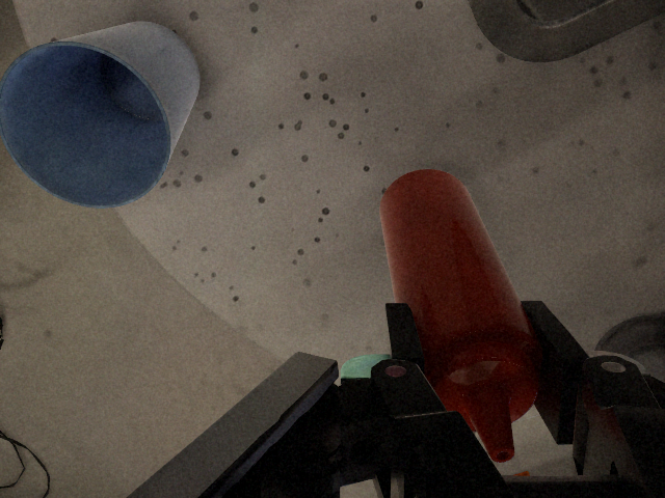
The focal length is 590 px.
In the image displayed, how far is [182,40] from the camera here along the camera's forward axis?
216mm

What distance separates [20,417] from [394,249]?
1.139 metres

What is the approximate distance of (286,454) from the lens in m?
0.105

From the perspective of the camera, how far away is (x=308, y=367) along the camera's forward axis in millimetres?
117

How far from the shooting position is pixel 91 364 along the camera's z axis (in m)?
1.036

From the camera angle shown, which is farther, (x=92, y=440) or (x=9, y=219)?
(x=92, y=440)

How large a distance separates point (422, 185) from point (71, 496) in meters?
1.274

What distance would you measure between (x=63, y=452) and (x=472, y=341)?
121.0cm

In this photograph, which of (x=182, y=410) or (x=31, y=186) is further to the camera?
(x=182, y=410)

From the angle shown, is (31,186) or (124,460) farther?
(124,460)

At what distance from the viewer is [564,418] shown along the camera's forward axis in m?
0.135

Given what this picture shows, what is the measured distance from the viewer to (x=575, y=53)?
21.9cm

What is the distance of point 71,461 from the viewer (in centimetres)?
116.2

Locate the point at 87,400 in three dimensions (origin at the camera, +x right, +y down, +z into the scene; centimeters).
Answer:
(-44.4, 27.6, 108.0)

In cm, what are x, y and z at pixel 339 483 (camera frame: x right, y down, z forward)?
(0.1, 4.9, 12.4)

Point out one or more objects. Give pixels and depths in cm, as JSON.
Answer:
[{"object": "blue cup", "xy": [94, 98], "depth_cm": 21.7}, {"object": "red squeeze bottle", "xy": [472, 322], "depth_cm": 14.1}]

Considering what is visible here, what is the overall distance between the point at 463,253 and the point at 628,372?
0.186ft

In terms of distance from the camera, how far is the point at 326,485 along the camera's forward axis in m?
0.120
